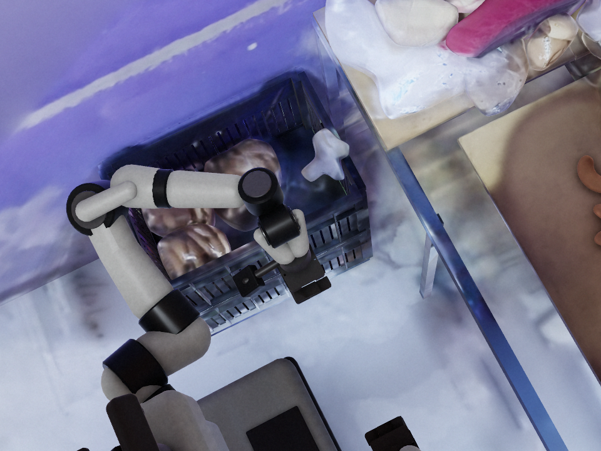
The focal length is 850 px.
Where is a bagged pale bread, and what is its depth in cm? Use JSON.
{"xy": [544, 53], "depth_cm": 168.9}
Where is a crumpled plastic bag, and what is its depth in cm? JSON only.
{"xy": [493, 74], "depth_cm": 169.9}
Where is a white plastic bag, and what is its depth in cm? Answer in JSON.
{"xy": [377, 54], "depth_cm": 171.8}
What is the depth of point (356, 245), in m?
2.282
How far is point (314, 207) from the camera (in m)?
2.228
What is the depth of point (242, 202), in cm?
134.7
